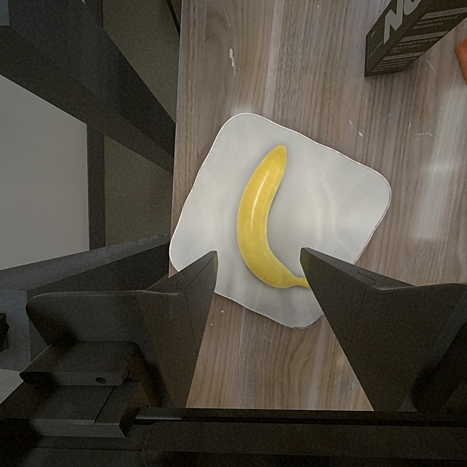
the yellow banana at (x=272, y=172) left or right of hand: right
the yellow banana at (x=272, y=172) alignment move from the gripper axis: 2 centimeters to the right / 5 centimeters up
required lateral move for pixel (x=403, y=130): right
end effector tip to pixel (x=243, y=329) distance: 17 centimeters
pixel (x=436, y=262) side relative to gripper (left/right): right
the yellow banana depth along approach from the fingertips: 8 centimeters
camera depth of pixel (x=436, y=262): 20 centimeters
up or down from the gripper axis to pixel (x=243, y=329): down
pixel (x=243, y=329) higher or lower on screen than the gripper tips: lower
